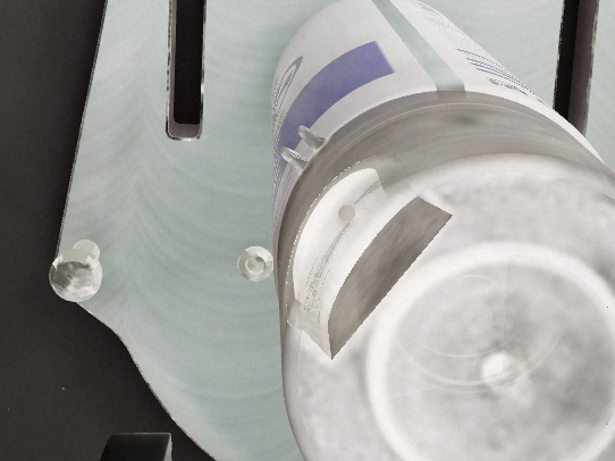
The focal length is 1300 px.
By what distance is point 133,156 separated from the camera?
378mm

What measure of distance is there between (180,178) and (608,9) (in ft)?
0.435

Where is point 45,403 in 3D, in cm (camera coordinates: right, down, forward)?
(-8.4, 5.6, 42.2)

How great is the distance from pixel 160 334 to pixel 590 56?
0.151 metres

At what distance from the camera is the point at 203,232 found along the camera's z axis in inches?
15.15

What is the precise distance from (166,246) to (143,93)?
4.6 cm

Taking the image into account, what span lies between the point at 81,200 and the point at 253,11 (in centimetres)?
7.5

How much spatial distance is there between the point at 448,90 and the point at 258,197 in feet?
0.577

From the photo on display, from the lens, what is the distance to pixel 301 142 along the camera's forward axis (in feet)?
0.759

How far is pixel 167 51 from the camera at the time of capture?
1.213 feet

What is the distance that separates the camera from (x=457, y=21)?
1.213ft

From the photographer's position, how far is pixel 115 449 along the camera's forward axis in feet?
0.479

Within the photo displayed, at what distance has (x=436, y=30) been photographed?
286 mm

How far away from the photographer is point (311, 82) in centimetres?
27.1

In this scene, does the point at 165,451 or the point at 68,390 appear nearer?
the point at 165,451

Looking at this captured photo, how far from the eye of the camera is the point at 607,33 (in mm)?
372

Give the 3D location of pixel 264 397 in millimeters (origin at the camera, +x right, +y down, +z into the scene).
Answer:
(-13, 51, 400)

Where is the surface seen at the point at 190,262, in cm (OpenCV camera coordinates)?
(-3.5, 1.0, 38.7)
